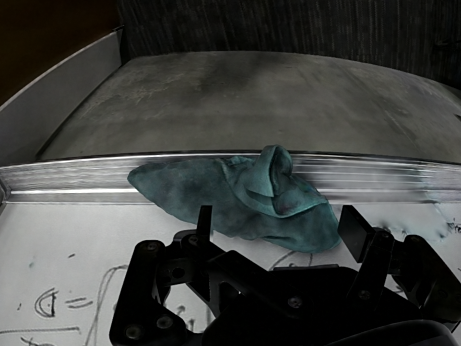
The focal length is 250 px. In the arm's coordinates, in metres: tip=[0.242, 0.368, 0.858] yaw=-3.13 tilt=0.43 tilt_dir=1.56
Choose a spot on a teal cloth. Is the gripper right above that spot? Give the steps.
Teal cloth: pixel (283, 214)
Spot straight below the gripper: (235, 20)
Offset right in the image ≈ 0.022 m
Offset up in the image ≈ -0.057 m
Image right, in the arm's axes = (cos(yaw), sin(yaw)) = (cos(-3.13), sin(-3.13)) = (-1.000, -0.012)
Image up, in the arm's axes = (-sin(yaw), cos(yaw)) = (0.012, -1.000)
Move = offset right × image right + offset up × image up = 0.022 × (-1.000, -0.012) + (-0.057) × (0.012, -1.000) = (-0.023, 0.057) m
Goal = tip + move = (0.242, 0.368) + (-0.023, 0.057) = (0.219, 0.425) m
Length of the move = √((-0.023)² + 0.057²) = 0.061 m
Lined up (within 0.02 m)? 0.061 ≥ 0.02, so no
